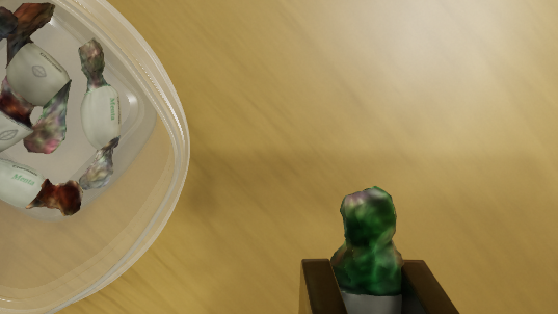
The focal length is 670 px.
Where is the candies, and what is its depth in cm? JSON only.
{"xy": [32, 185], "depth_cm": 27.6}
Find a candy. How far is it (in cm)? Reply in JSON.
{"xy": [6, 111], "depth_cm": 26.7}
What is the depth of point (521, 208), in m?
0.303
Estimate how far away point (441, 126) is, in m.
0.291
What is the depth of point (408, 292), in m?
0.152
